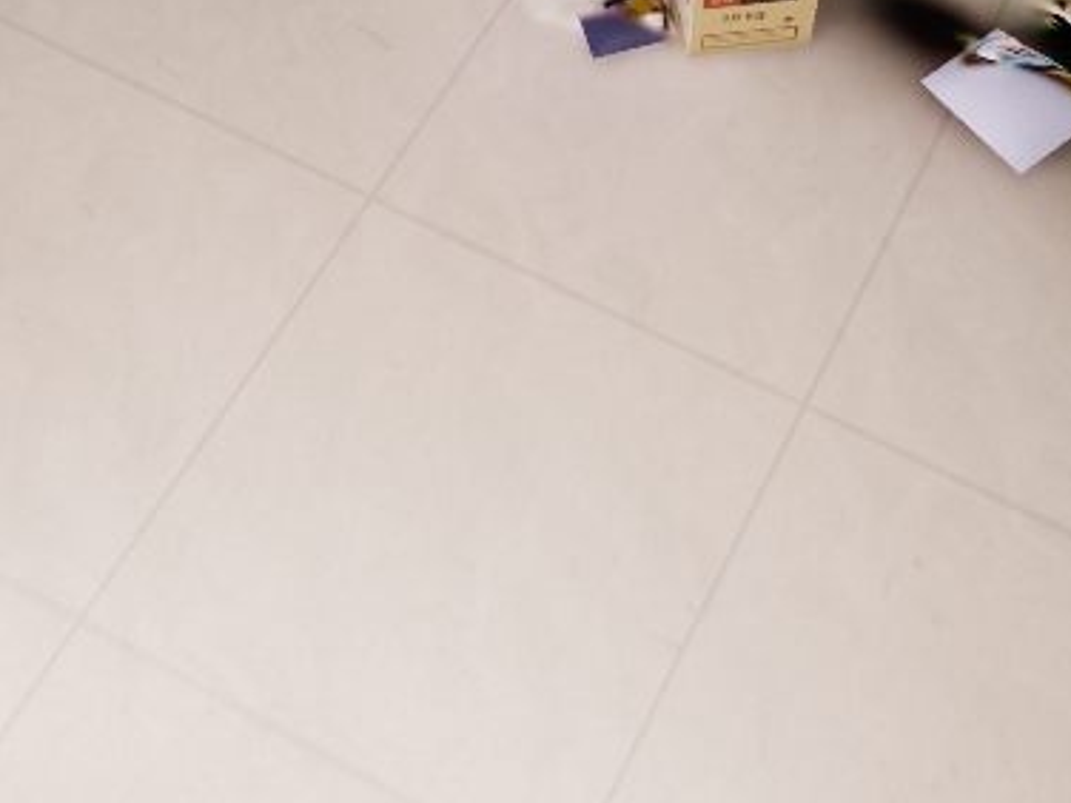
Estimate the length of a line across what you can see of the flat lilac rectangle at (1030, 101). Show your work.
Physical size: about 18.2 cm
Edges: (971, 46), (1070, 139)
Size in the image = sqrt((1070 - 971)^2 + (139 - 46)^2) = 136 px
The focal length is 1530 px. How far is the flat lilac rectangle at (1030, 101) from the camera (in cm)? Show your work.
Distance from the camera = focal length * physical size / size in the image = 1530 * 18.2 / 136 = 204.8 cm
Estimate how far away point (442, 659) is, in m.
1.696
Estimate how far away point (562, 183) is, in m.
1.973
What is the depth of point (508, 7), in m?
2.092
